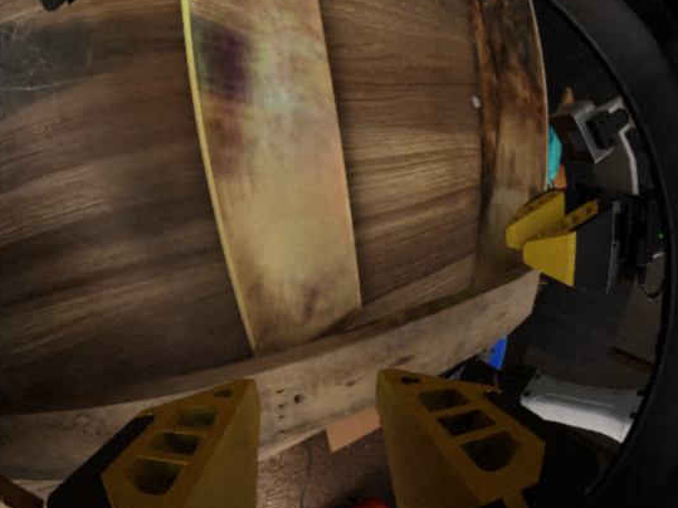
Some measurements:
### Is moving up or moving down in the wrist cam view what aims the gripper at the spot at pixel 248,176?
up

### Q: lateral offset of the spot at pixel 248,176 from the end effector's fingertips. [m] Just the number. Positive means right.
-0.04

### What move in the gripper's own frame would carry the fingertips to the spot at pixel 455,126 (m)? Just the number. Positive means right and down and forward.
(+0.19, -0.10, +0.28)

